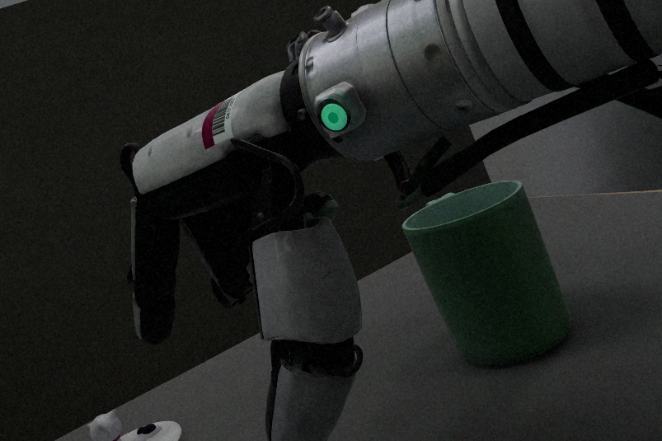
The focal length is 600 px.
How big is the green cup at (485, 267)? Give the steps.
Real size ~ 12.8 cm
Opposite edges: (457, 193), (520, 360)
Size in pixels = sqrt((520 - 457)**2 + (360 - 193)**2) = 178 px
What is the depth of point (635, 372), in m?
0.328
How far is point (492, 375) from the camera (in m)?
0.386
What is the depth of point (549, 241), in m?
0.582
